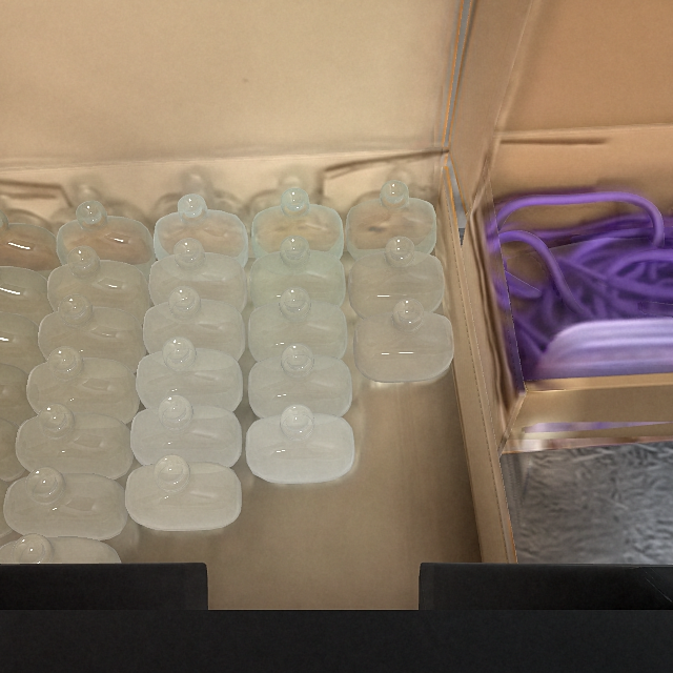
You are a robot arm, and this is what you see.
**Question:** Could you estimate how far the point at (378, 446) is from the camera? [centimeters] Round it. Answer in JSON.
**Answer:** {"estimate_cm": 29}

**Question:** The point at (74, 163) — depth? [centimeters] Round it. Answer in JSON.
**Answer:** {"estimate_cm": 29}

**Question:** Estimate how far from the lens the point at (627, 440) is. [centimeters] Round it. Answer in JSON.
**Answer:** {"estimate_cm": 29}

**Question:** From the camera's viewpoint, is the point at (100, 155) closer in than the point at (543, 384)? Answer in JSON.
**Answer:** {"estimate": false}

